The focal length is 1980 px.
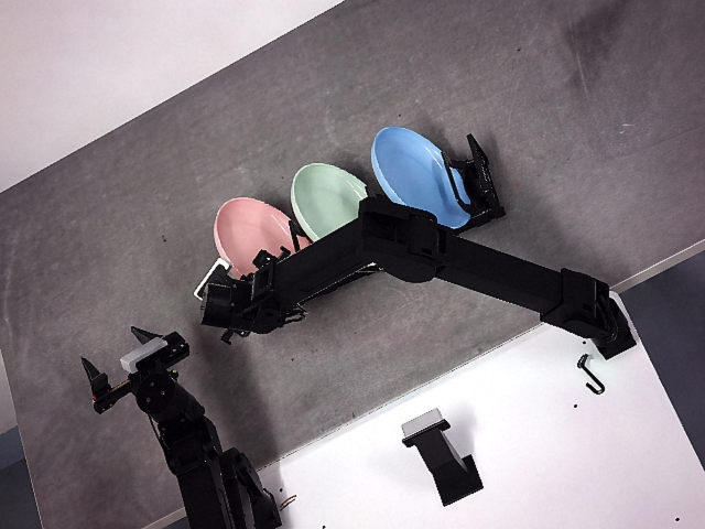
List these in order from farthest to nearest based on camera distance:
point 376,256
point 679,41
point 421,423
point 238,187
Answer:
point 238,187
point 679,41
point 421,423
point 376,256

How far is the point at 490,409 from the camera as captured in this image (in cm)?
294.5

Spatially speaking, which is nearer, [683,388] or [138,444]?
[138,444]

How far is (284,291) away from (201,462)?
10.55 inches

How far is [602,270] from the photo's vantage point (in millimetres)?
2984

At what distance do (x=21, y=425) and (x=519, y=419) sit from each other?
2.885 feet

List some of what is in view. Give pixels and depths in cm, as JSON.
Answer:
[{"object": "black dish rack", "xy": [481, 190], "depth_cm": 312.4}]

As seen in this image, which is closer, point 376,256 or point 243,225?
point 376,256

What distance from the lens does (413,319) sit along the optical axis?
121.22 inches

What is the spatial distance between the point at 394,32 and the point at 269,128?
0.882 feet

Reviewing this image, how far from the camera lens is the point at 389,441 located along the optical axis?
298.9cm

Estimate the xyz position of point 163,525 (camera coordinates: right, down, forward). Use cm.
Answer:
(-29.7, 40.9, 310.5)

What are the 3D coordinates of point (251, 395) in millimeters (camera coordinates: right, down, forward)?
(-160, 207, 3134)

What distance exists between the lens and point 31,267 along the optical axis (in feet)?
11.310

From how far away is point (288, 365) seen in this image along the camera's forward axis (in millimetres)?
3133

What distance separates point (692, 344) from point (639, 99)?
76.5cm

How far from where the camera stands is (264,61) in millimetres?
3454

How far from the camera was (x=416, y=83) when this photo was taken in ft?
10.815
